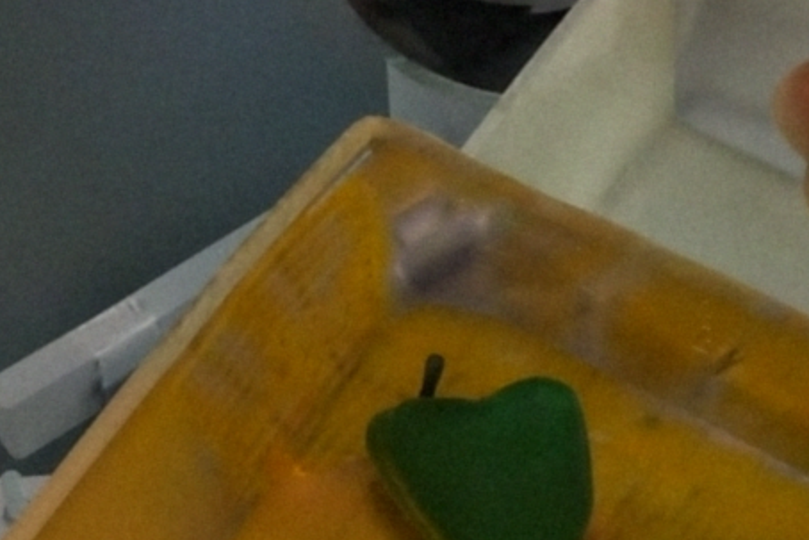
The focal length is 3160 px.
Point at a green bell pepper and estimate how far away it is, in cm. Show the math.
Position in the image: (530, 498)
Endpoints: (365, 445), (595, 493)
Size in the image = sqrt((595 - 365)^2 + (493 - 445)^2) = 235 px
Physical size ≈ 7.9 cm
Depth = focal length * physical size / size in the image = 3160 * 7.9 / 235 = 106.2 cm
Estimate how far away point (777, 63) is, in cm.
134.4
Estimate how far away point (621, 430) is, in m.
1.10
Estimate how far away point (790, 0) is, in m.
1.31
